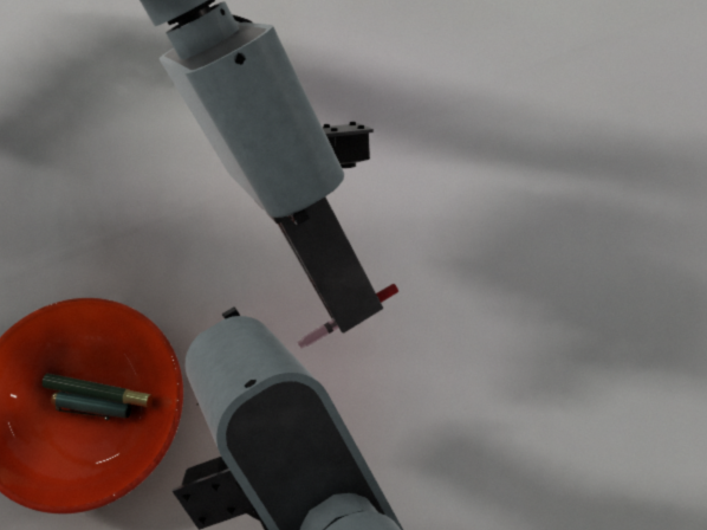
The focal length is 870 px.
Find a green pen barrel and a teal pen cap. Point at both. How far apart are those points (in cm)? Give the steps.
Green pen barrel: pixel (137, 400), depth ≈ 62.9 cm
Teal pen cap: pixel (72, 399), depth ≈ 63.8 cm
Gap across the image ≈ 5.0 cm
Depth gap = 63.8 - 62.9 = 0.9 cm
Straight-line distance = √(gap across the image² + depth gap²) = √(5.0² + 0.9²) = 5.1 cm
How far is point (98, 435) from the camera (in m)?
0.643
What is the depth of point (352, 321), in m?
0.535
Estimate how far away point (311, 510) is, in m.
0.361
